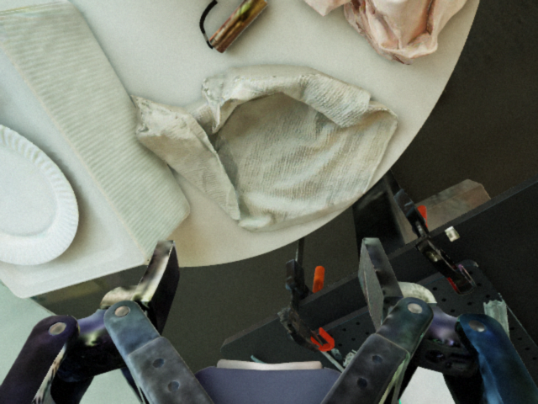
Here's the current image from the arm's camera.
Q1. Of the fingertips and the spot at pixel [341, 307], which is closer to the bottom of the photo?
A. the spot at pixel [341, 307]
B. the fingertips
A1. A.

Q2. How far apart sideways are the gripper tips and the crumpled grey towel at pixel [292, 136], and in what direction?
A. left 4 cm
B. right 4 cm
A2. B.

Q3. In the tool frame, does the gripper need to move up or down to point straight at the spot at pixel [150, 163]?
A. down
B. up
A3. A.

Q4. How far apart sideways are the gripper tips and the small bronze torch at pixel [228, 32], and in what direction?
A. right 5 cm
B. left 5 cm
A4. B.

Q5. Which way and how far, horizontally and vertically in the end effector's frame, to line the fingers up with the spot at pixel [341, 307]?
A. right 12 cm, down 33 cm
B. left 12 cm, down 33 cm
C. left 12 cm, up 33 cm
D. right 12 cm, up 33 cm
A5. A.

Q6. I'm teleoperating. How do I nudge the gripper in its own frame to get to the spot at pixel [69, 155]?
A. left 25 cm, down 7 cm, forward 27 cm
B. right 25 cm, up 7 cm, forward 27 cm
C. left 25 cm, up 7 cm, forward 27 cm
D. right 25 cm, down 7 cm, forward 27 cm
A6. A.

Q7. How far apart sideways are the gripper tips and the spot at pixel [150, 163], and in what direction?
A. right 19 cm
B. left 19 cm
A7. B.

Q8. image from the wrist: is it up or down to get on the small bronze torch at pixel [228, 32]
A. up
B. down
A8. A.

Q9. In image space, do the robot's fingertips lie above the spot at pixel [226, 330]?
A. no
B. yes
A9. B.

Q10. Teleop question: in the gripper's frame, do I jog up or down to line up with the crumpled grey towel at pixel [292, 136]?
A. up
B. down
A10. B.

